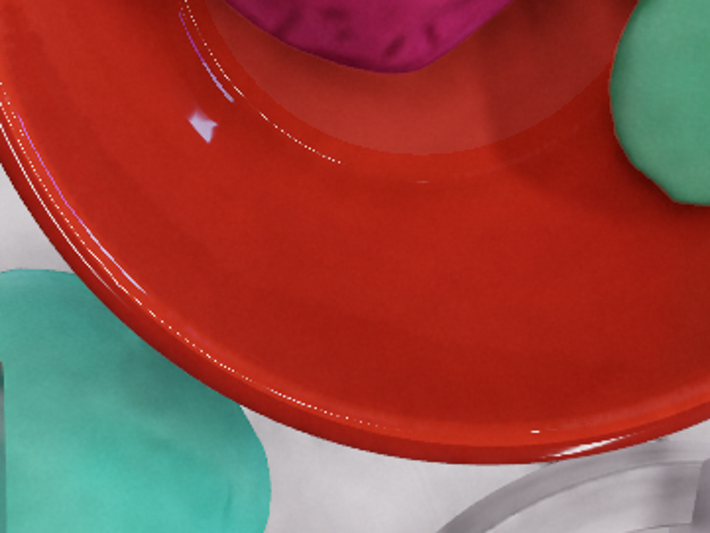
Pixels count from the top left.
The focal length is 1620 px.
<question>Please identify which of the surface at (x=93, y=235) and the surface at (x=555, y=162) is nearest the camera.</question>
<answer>the surface at (x=93, y=235)</answer>
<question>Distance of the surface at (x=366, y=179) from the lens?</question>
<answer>27.4cm</answer>
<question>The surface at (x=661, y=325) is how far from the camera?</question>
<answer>25.4cm</answer>
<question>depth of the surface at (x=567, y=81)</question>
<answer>28.0cm</answer>
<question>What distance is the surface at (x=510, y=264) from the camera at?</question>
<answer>26.8cm</answer>
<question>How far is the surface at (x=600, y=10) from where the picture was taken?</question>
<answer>28.0cm</answer>
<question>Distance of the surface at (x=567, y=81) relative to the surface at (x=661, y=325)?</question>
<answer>4.9cm</answer>
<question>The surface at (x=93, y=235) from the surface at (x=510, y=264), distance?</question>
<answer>7.9cm</answer>
